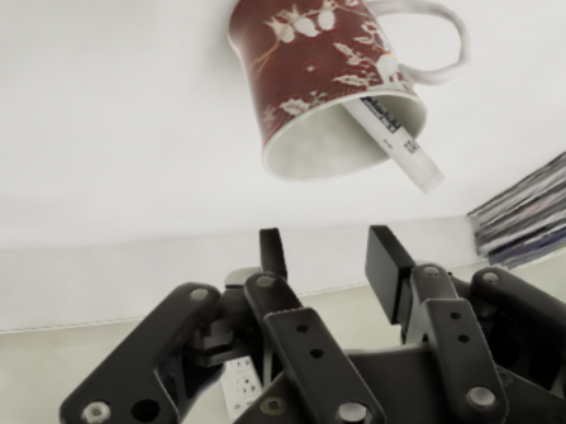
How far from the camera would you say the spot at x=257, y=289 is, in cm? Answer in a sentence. The spot at x=257, y=289 is at a depth of 12 cm.
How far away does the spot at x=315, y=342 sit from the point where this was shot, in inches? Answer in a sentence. The camera is separated from the spot at x=315, y=342 by 4 in.
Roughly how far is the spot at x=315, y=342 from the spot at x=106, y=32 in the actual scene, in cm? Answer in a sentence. Between the spot at x=315, y=342 and the spot at x=106, y=32, the distance is 22 cm.
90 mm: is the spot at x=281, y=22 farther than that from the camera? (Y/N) Y
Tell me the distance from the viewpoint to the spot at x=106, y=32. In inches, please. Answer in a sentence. The camera is separated from the spot at x=106, y=32 by 9 in.
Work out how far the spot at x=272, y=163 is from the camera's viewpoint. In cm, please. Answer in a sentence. Looking through the camera, the spot at x=272, y=163 is about 25 cm away.
